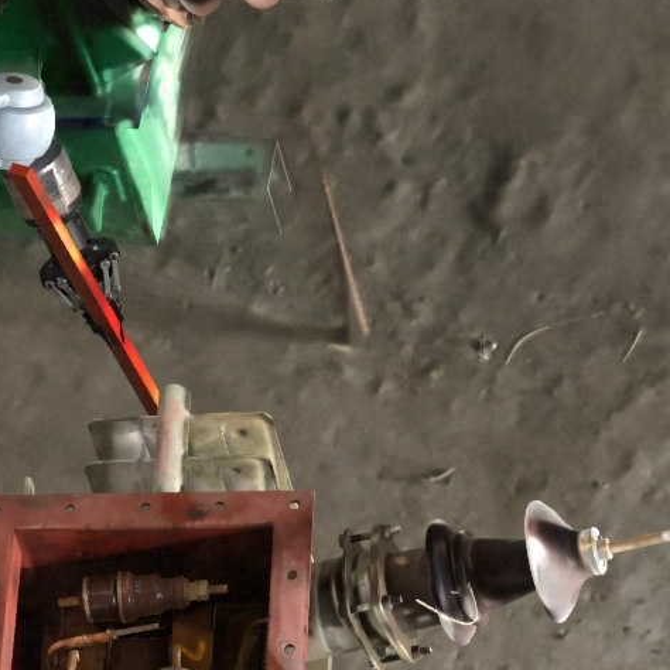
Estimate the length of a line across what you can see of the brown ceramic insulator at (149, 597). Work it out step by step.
Real size ≈ 9.7 cm
Endpoints: (114, 597), (208, 597)
Apparent size = 208 - 114 = 94 px
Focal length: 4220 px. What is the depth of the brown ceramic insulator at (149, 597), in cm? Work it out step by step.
Depth = focal length * real size / apparent size = 4220 * 9.7 / 94 = 435.5 cm
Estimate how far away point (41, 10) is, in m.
4.72
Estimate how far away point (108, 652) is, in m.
4.34
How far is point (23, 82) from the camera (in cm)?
453.2
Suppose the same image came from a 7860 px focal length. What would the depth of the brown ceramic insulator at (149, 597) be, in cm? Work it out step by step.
Depth = focal length * real size / apparent size = 7860 * 9.7 / 94 = 811.1 cm
